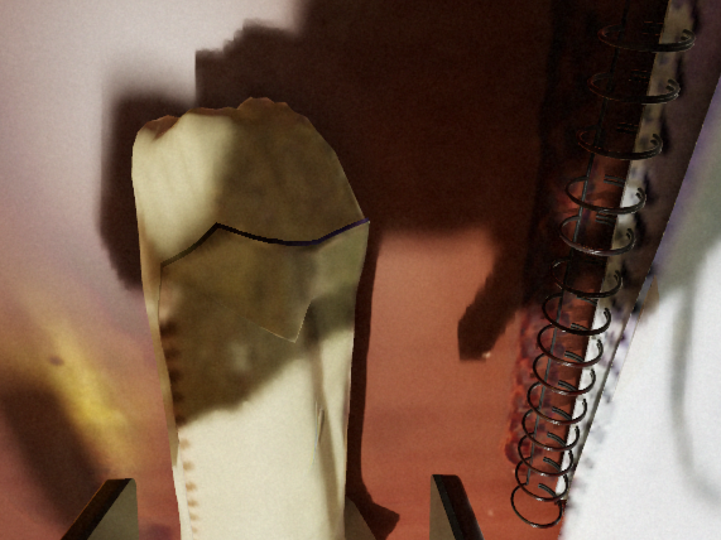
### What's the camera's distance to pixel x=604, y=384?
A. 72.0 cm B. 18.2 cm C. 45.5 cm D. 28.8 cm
B

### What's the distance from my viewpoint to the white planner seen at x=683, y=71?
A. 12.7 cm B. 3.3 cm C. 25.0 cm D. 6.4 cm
A

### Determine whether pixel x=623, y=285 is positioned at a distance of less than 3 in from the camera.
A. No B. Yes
A

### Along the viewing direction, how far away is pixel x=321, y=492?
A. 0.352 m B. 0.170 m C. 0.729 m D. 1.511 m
B

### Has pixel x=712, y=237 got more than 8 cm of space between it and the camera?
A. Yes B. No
A

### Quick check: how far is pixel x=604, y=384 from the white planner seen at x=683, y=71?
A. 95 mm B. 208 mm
A

